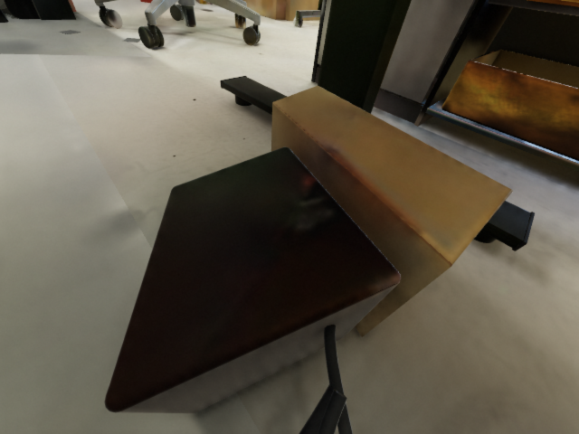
Prompt: If you measured straight from pixel x=23, y=317 to the dark case near x=274, y=236 with a ruler, what would you get? (in inches) Format: JSON
Response: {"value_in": 9.7}

Prompt: depth from camera for the office chair near x=150, y=41
(in inches) Format: JSON
Response: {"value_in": 29.4}

Prompt: Say the depth of the dark case near x=274, y=236. (in inches) Format: JSON
Response: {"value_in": 5.0}

Prompt: Pixel x=264, y=136 nearer to the lens than pixel x=532, y=320? Format: JSON
Response: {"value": false}

